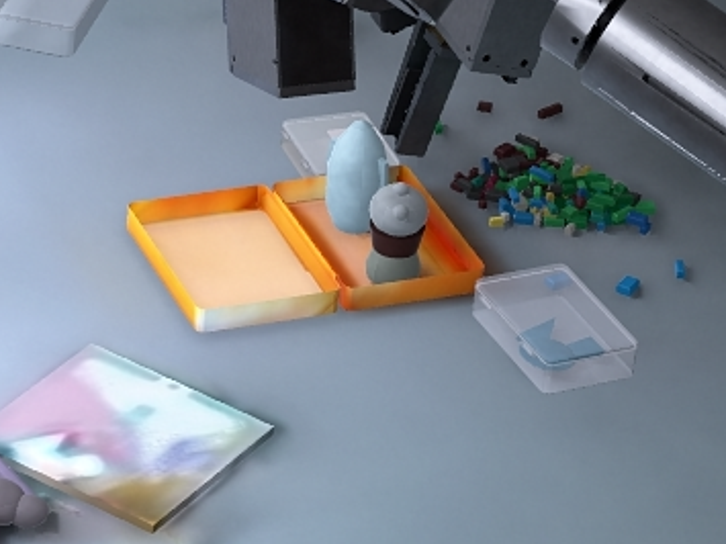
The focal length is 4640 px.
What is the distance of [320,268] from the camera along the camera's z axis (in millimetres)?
2804

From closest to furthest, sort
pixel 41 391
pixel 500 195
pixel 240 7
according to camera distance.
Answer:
pixel 240 7
pixel 41 391
pixel 500 195

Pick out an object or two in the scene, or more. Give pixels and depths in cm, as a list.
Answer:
- clear tray (547, 299): 276.7 cm
- orange rectangular container (246, 236): 285.1 cm
- flat pastel rectangle (111, 434): 264.5 cm

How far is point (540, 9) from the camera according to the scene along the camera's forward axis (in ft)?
9.244

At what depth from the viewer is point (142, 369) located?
2.706 meters

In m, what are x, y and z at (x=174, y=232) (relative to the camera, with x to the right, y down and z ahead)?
(-0.115, -0.024, 2.848)

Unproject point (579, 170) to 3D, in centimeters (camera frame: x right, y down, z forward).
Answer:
(13.7, -6.4, 294.3)

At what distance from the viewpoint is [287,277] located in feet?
9.232

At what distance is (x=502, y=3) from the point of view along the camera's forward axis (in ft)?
9.201

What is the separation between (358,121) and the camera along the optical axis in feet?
9.300

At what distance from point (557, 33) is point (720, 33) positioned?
0.081 meters

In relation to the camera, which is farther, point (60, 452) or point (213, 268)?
point (213, 268)

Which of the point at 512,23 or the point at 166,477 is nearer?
the point at 166,477

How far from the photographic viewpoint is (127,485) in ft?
8.540

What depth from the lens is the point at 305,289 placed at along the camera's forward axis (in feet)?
9.199

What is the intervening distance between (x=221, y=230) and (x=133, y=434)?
243mm

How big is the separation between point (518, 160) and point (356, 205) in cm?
14.5

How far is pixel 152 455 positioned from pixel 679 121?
1.610 ft
